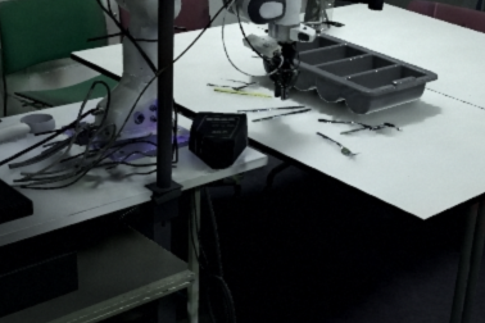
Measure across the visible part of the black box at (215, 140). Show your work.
Physical span ≈ 14.6 cm
Endpoints: (188, 140), (247, 140)
Span in the image = 247 - 188 = 59 px
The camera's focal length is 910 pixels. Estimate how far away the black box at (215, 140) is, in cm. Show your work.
Distance = focal length × physical span / span in the image = 910 × 14.6 / 59 = 225.2 cm
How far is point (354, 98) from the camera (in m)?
2.67
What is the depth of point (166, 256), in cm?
240.1
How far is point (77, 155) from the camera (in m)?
2.18
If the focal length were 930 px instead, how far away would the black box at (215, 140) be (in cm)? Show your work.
Distance = focal length × physical span / span in the image = 930 × 14.6 / 59 = 230.1 cm
